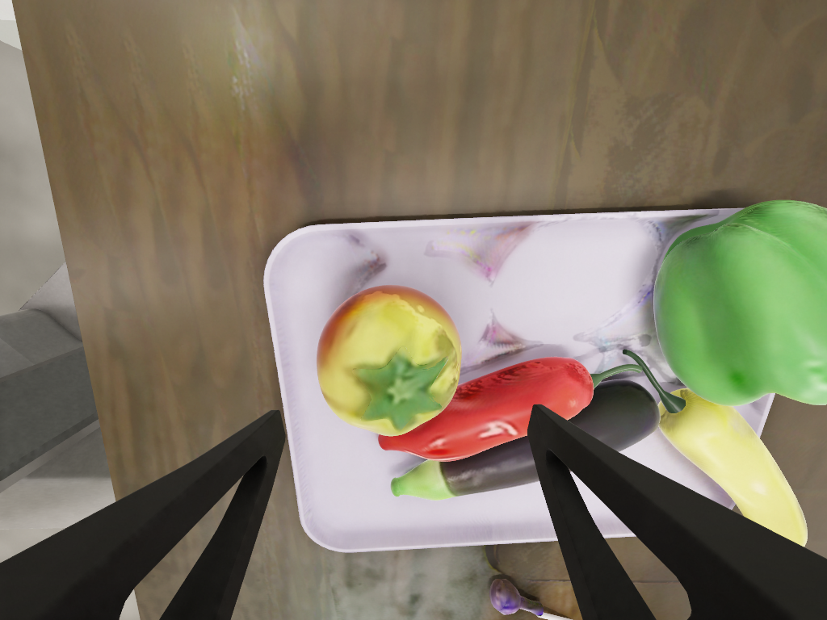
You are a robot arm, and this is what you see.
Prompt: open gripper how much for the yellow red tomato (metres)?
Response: approximately 0.064 meters

